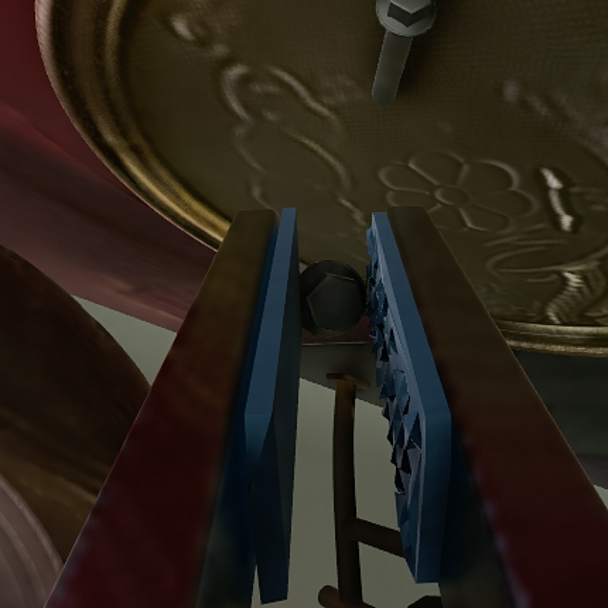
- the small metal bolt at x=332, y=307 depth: 0.090 m
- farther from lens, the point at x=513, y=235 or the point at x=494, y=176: the point at x=513, y=235
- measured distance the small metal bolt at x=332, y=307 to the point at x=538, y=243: 0.151 m
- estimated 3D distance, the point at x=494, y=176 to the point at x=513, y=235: 0.039 m
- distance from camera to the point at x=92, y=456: 0.252 m
